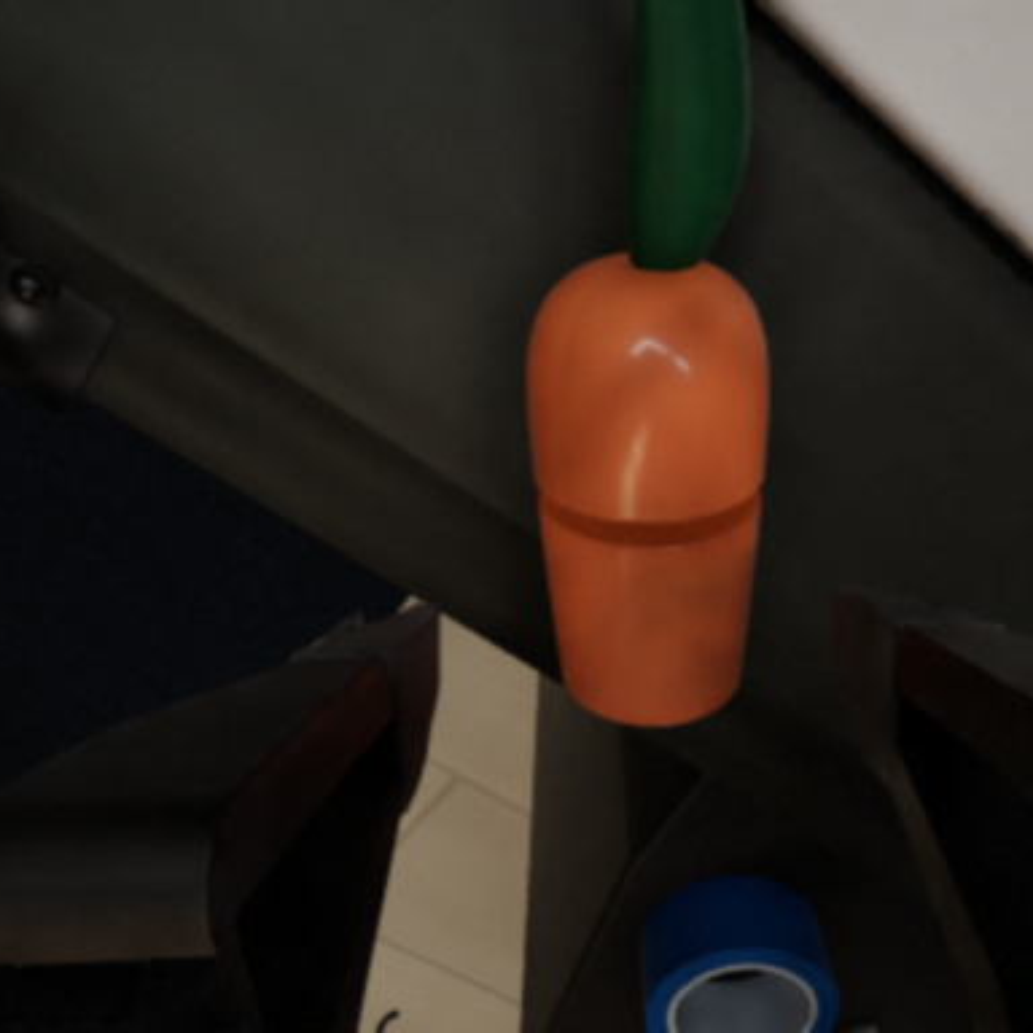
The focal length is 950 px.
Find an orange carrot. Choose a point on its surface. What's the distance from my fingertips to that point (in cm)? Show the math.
Where the fingertips would meet: at (635, 607), depth ~ 14.9 cm
Orange carrot: at (614, 466), depth ~ 14.2 cm
Forward = object depth - fingertip depth = 14.2 - 14.9 = -0.7 cm
Right of the fingertips ~ -0.3 cm
Down from the fingertips ~ -2.2 cm
Straight-line distance = sqrt(forward**2 + right**2 + down**2) = sqrt((-0.7)**2 + (-0.3)**2 + (-2.2)**2) = 2.3 cm
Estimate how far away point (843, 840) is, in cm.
23.1
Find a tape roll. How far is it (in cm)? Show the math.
Position in the image: (792, 942)
Edge pixels: (640, 954), (825, 954)
Apparent size = 825 - 640 = 185 px
Real size ~ 9.8 cm
Depth = focal length * real size / apparent size = 950 * 9.8 / 185 = 50.3 cm
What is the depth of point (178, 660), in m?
1.104
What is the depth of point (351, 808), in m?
0.119
